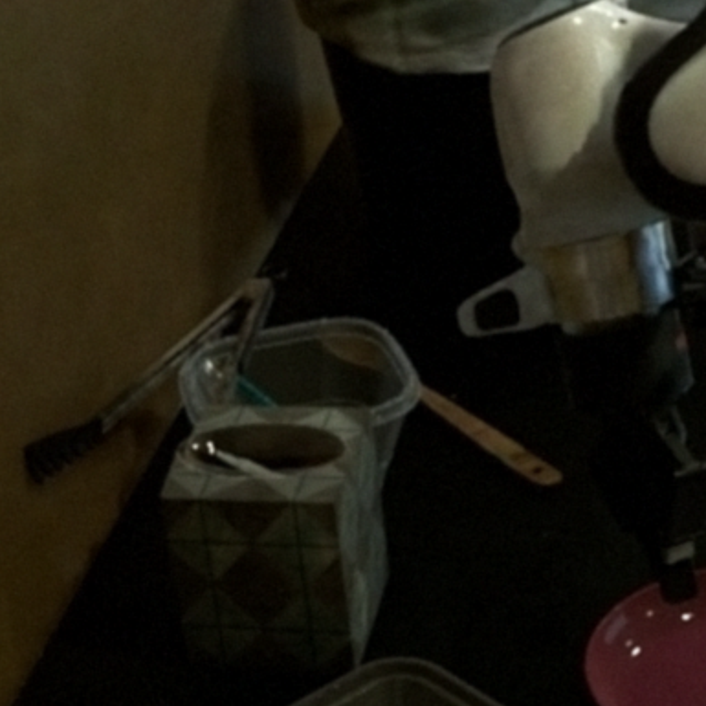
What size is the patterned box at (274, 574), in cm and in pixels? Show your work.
Physical size ≈ 16.8 cm
Endpoints: (274, 407), (274, 671)
Size in the image = 671 − 407 = 264 px
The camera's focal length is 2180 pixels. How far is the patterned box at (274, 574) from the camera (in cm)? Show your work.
Distance from the camera = focal length × physical size ÷ size in the image = 2180 × 16.8 ÷ 264 = 138.7 cm
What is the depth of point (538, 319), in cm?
128.4
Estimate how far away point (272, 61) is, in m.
1.920
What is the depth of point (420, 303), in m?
1.793
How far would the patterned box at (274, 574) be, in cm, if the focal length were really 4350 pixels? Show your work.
Distance from the camera = focal length × physical size ÷ size in the image = 4350 × 16.8 ÷ 264 = 276.8 cm
